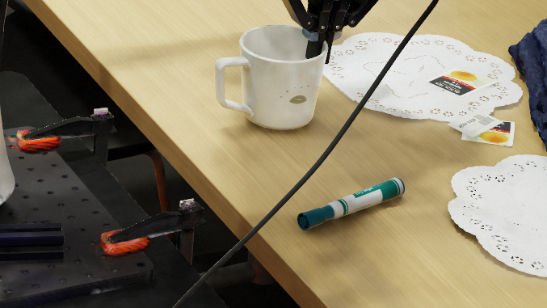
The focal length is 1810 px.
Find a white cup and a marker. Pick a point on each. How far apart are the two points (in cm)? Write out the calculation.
White cup: pixel (287, 84), depth ≈ 190.5 cm
Marker: pixel (389, 188), depth ≈ 181.9 cm
Difference across the image ≈ 15.3 cm
Depth difference = 190.5 - 181.9 = 8.6 cm
Distance = √(difference across the image² + depth difference²) = √(15.3² + 8.6²) = 17.6 cm
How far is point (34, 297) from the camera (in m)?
1.586
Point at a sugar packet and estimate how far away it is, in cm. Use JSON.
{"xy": [470, 122], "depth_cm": 199.0}
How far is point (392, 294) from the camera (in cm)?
167.5
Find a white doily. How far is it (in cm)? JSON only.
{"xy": [490, 191], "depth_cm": 186.3}
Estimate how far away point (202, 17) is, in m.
2.195
